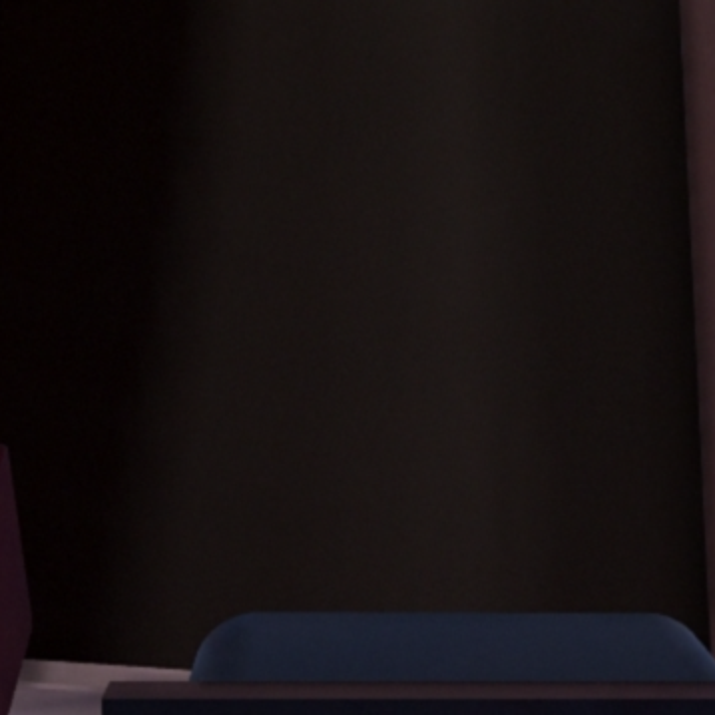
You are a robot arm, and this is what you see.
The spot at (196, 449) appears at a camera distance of 300 millimetres.
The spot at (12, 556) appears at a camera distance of 148 millimetres.
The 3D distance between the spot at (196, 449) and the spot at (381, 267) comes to 57 millimetres.
